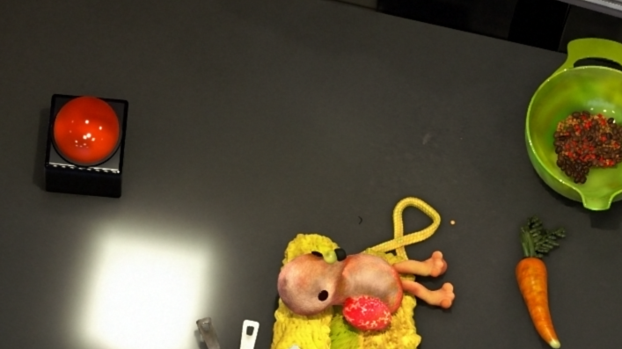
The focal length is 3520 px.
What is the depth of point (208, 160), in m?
4.552
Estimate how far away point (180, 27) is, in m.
4.634
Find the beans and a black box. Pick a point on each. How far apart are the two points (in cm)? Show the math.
Beans: pixel (612, 137), depth ≈ 461.8 cm
Black box: pixel (90, 149), depth ≈ 442.5 cm
Difference in the image plane ≈ 66.5 cm
Depth difference = 461.8 - 442.5 = 19.3 cm
Distance = √(difference in the image plane² + depth difference²) = √(66.5² + 19.3²) = 69.2 cm
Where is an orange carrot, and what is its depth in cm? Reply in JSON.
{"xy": [537, 304], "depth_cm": 445.7}
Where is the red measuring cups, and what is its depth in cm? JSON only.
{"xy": [207, 335], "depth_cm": 439.9}
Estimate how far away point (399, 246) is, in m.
4.520
